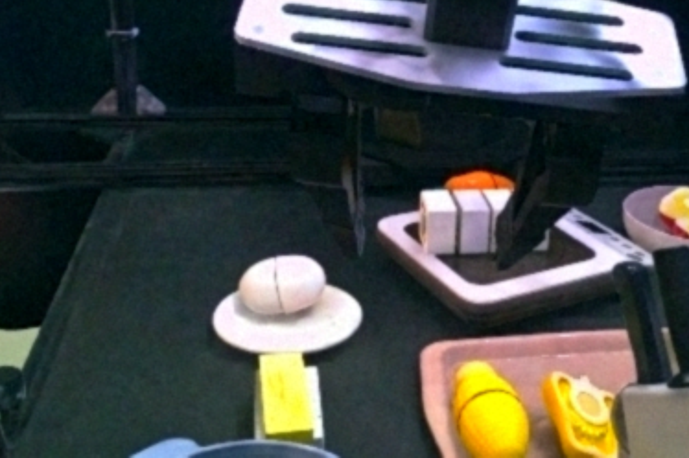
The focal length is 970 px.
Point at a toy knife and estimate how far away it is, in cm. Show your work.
Location: (636, 304)
Edge pixels: (626, 261), (656, 384)
Apparent span = √((656 − 626)² + (384 − 261)²) = 127 px
Physical span ≈ 5.4 cm
Distance from the camera = focal length × physical span / apparent span = 970 × 5.4 / 127 = 41.2 cm
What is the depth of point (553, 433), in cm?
56.4
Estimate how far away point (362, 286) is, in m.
0.731
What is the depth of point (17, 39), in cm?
106.1
